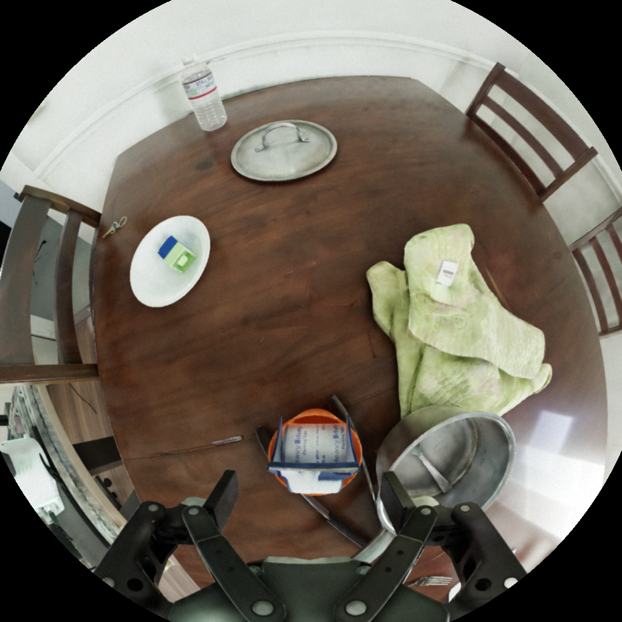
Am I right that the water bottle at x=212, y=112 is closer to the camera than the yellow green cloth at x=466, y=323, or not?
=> No.
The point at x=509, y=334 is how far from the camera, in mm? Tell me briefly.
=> I'd say 210 mm.
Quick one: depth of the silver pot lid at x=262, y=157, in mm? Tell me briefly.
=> I'd say 336 mm.
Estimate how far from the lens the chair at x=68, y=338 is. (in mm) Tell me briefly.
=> About 250 mm.
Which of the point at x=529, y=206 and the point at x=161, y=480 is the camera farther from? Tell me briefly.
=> The point at x=529, y=206 is farther.
